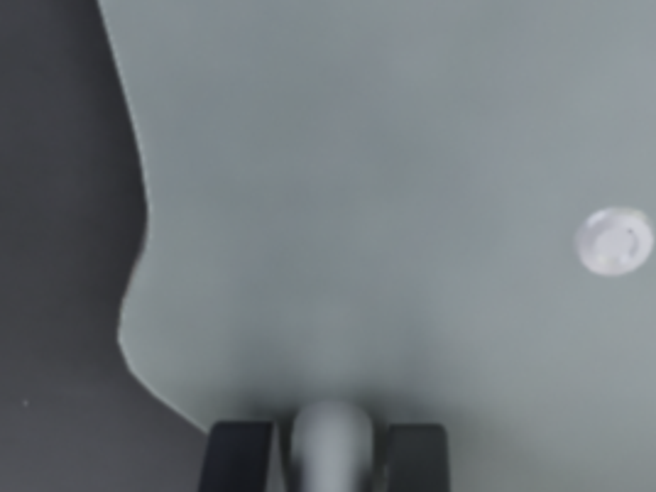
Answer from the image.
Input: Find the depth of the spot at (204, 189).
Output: 4.2 inches
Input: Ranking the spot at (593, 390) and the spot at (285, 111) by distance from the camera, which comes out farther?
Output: the spot at (593, 390)
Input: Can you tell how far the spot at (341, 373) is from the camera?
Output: 4.7 inches
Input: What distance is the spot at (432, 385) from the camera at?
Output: 4.8 inches
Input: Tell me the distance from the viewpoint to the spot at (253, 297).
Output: 4.5 inches
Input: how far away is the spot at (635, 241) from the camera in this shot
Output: 4.3 inches
